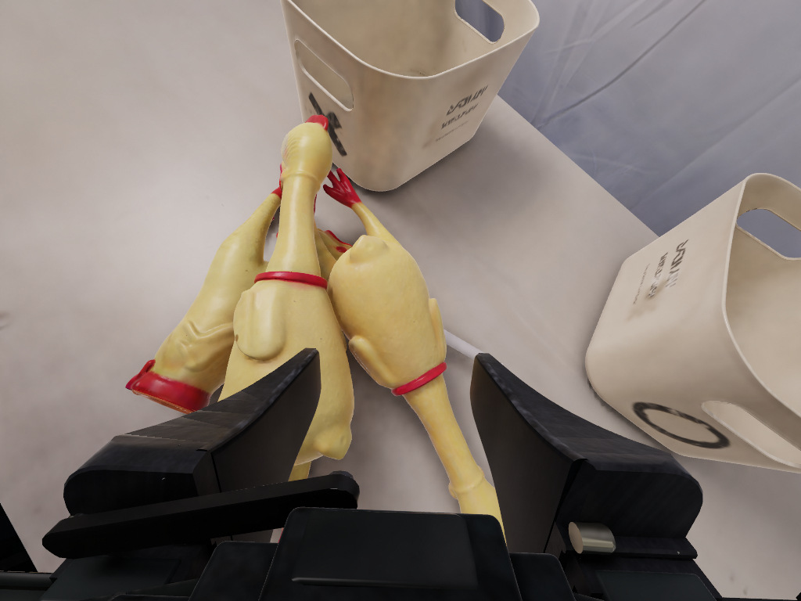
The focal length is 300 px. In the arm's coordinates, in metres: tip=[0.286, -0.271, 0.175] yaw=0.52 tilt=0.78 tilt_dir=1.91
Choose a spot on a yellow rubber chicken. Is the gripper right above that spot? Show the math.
Yellow rubber chicken: pixel (413, 363)
Where the gripper would land: (361, 401)
Gap right in the image ≈ 0.030 m
Gap up in the image ≈ 0.022 m
Image right, in the arm's axes = (cos(yaw), sin(yaw)) = (cos(0.52), sin(0.52)) = (0.868, 0.497)
Image up, in the arm's axes = (-sin(yaw), cos(yaw)) = (-0.497, 0.868)
Move = gap right × image right + gap up × image up = 0.030 × (0.868, 0.497) + 0.022 × (-0.497, 0.868) = (0.015, 0.034) m
Goal = tip + move = (0.286, -0.271) + (0.015, 0.034) = (0.301, -0.237) m
Distance to move = √(0.015² + 0.034²) = 0.037 m
Lined up (within 0.02 m)? 0.037 ≥ 0.02, so no
